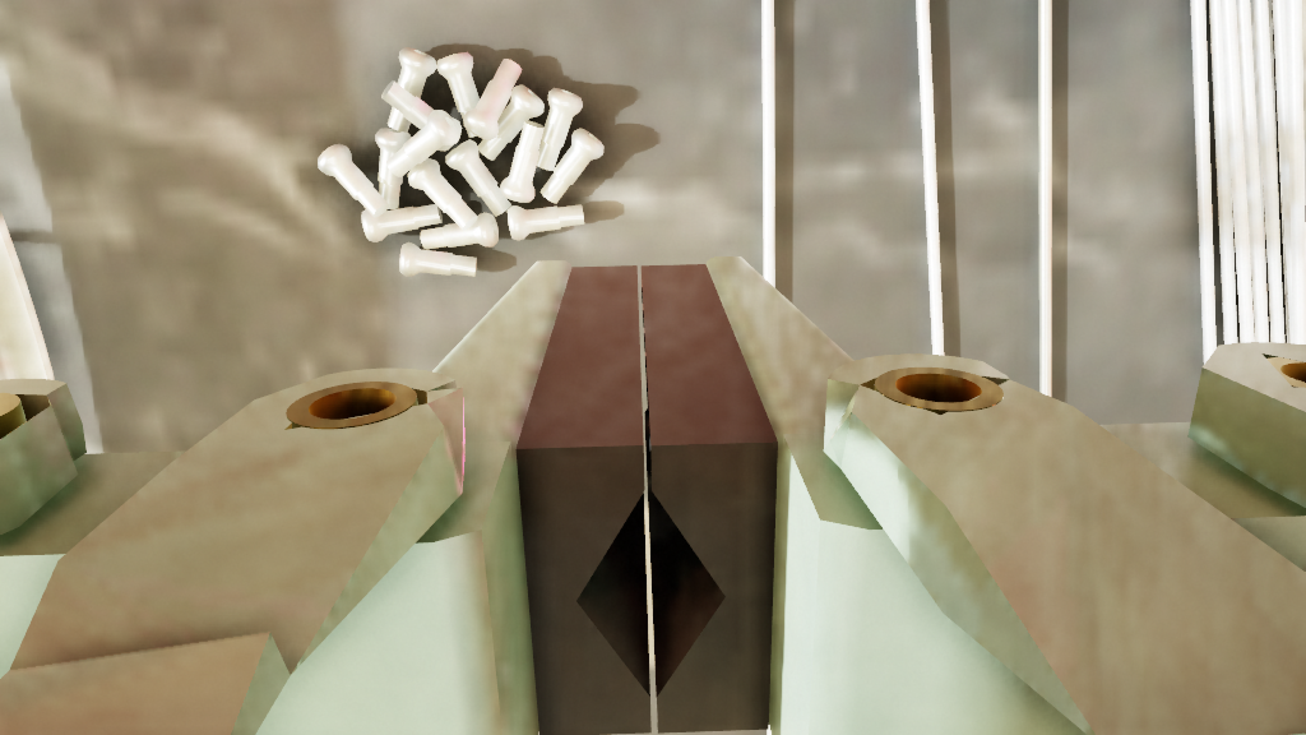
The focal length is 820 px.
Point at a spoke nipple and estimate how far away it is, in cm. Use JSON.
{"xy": [481, 230], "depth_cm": 14.6}
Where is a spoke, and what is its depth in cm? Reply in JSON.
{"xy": [769, 60], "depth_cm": 14.2}
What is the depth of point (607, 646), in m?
0.053
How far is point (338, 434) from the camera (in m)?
0.036
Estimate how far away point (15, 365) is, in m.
0.152
